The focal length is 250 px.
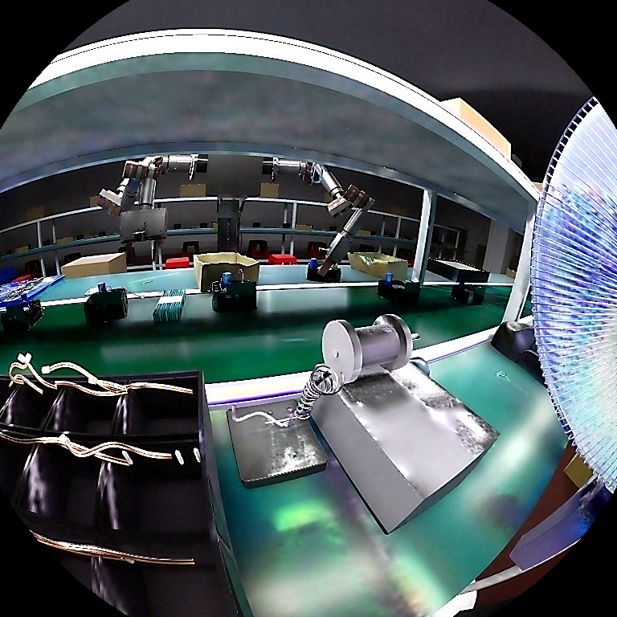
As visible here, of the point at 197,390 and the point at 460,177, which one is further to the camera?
the point at 460,177

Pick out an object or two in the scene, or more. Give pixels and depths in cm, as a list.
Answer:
- cardboard box (392, 265): 98.2 cm

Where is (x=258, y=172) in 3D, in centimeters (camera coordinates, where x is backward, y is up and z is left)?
(-110.7, 69.6, 25.7)

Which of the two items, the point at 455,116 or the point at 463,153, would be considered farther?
the point at 463,153

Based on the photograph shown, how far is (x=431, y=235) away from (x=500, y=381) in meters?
0.71

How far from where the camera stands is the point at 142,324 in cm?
46.2

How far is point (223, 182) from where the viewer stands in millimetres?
1067

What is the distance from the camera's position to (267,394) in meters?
0.32

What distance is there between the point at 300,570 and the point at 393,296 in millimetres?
713

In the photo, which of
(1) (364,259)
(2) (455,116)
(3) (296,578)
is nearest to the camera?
(3) (296,578)

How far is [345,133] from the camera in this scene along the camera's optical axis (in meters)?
0.44

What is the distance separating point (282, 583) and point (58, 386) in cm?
29.1

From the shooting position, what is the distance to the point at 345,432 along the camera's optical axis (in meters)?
0.21

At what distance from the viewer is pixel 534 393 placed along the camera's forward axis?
32.5 cm

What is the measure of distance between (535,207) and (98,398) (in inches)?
39.63

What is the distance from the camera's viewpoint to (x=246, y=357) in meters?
0.40

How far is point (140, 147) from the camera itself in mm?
438

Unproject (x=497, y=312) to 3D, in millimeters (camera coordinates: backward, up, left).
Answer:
(-755, -17, -732)
